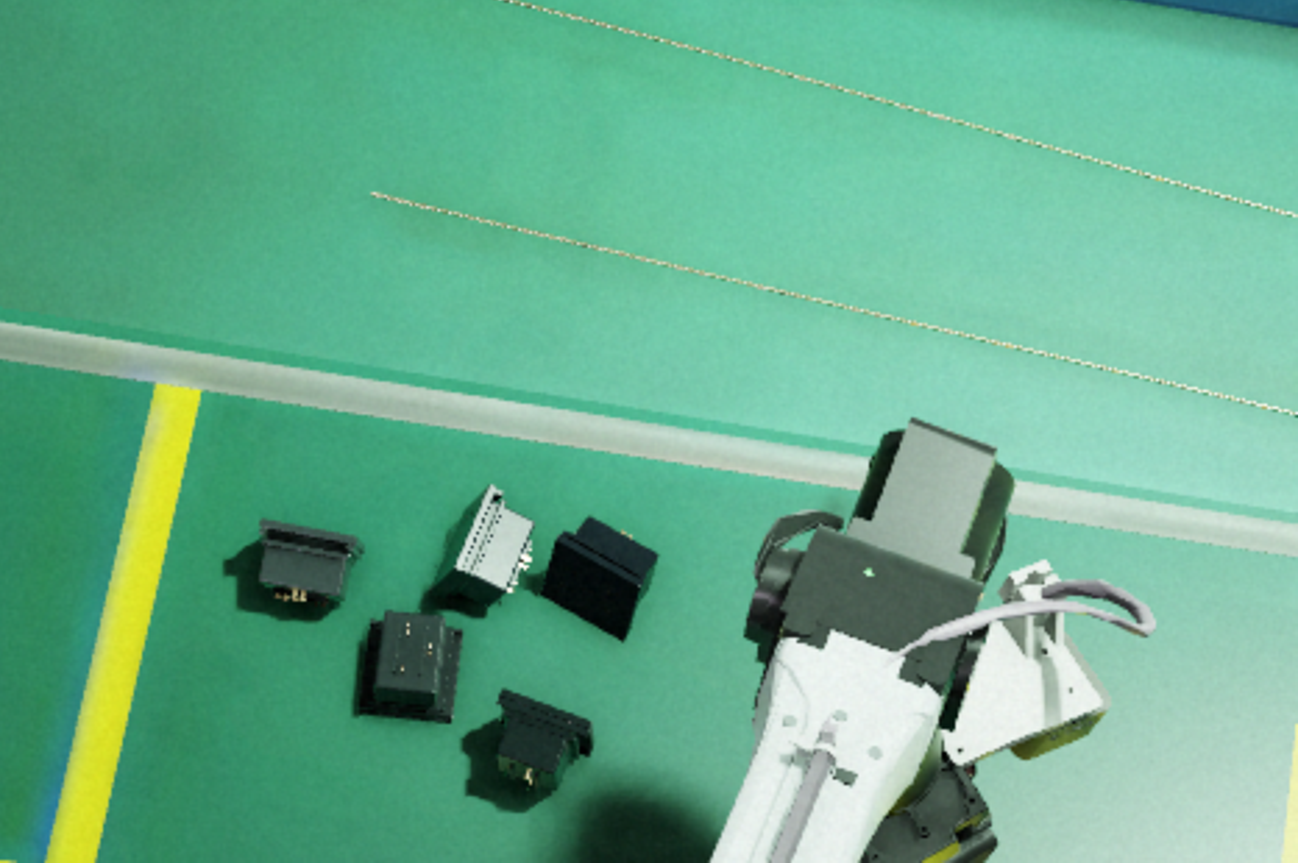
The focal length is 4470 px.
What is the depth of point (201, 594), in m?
2.062
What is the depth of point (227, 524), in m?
2.077
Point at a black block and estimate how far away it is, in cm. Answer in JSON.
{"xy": [547, 730], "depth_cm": 198.6}
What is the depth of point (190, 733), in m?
2.032
